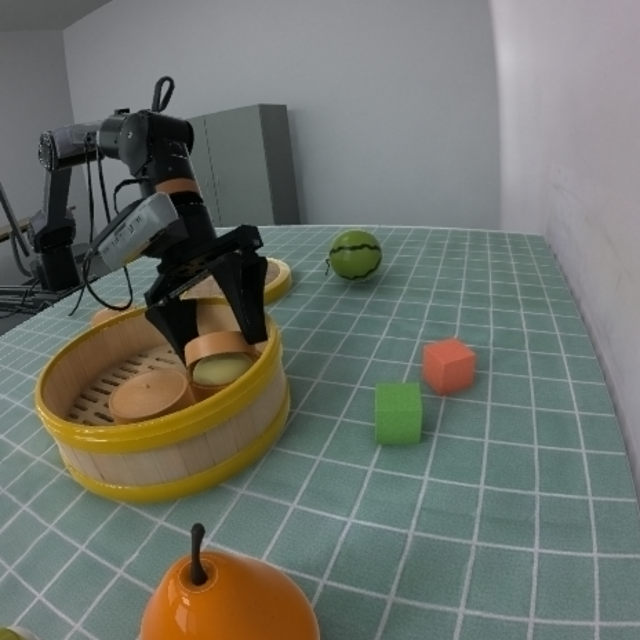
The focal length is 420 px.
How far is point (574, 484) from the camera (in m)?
0.230
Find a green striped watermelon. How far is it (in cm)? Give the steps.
Position in the image: (363, 251)
Edge pixels: (337, 275), (373, 235)
Apparent size = √((373 − 337)² + (275 − 235)²) = 54 px
Real size ≈ 7.3 cm
Distance = focal length × real size / apparent size = 420 × 7.3 / 54 = 56.8 cm
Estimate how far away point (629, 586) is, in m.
0.153
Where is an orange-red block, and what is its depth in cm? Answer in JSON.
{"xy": [458, 366], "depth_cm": 33.0}
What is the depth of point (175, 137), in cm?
37.0
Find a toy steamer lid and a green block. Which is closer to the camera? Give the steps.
Toy steamer lid: pixel (228, 342), depth ≈ 32.5 cm
Green block: pixel (389, 424), depth ≈ 28.8 cm
Depths: 28.8 < 32.5
Closer to the camera: green block
